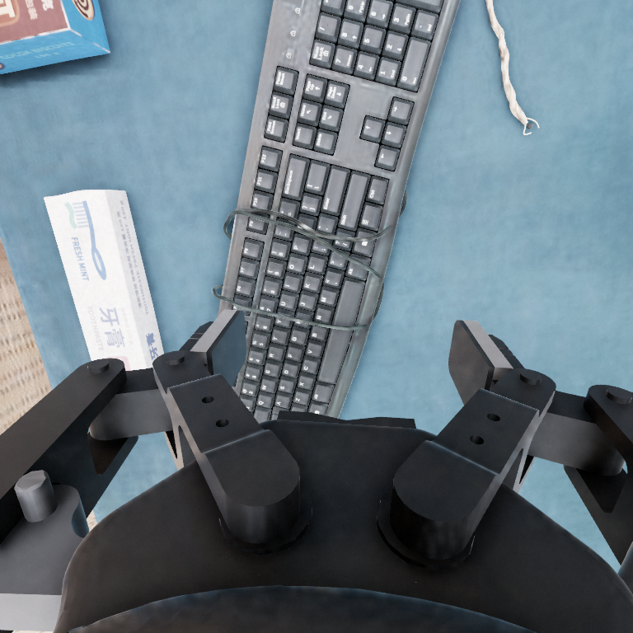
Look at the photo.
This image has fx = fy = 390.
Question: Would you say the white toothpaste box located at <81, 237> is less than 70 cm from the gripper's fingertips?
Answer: Yes.

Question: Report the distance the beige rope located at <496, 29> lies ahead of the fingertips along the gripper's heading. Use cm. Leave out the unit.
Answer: 25.8

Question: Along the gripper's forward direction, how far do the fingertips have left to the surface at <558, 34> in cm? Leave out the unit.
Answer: 26.2

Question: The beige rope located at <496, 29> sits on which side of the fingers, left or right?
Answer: right

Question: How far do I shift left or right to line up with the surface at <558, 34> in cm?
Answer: 16.7 to the right

